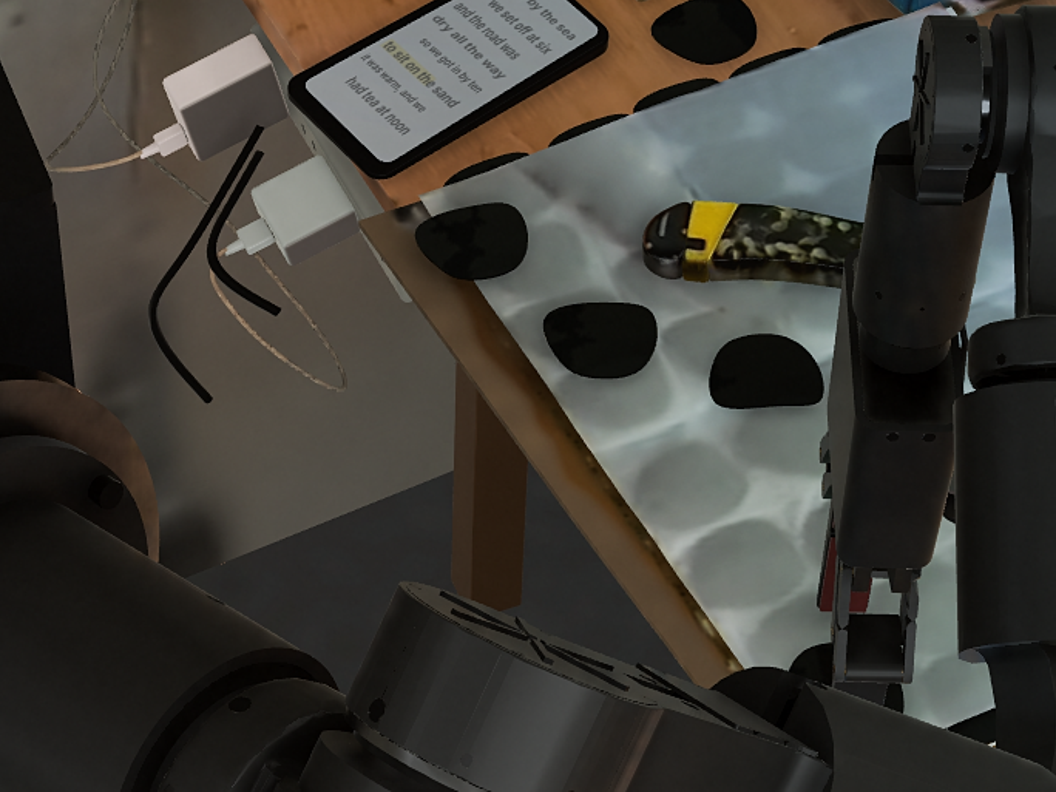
**For my lab report, what is the width of the white charger near (292, 206)?
1: 7 cm
2: 4 cm**
2

**open gripper how much for the dark lens near (624, 332)?
1: 3 cm
2: 9 cm
3: 5 cm**
3

